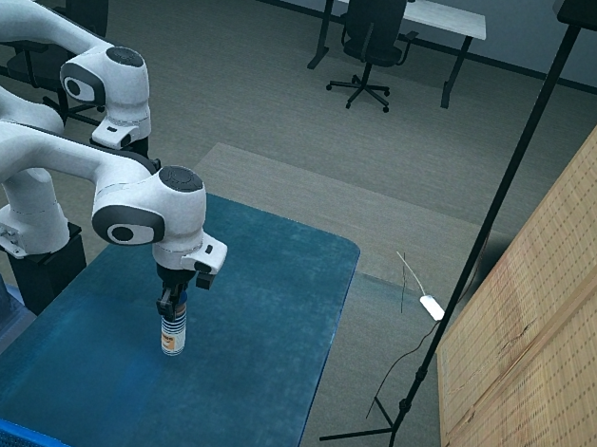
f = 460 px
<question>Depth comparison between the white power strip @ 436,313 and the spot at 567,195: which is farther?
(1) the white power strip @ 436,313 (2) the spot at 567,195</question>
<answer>1</answer>
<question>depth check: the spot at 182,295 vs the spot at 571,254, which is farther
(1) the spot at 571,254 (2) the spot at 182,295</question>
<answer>1</answer>
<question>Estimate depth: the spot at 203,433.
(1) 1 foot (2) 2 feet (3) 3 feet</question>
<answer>3</answer>
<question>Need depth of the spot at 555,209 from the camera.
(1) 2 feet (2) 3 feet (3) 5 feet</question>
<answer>3</answer>
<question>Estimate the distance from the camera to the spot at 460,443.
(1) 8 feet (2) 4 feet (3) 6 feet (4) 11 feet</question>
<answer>3</answer>
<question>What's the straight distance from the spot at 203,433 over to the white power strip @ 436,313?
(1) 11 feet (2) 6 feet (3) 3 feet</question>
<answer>2</answer>
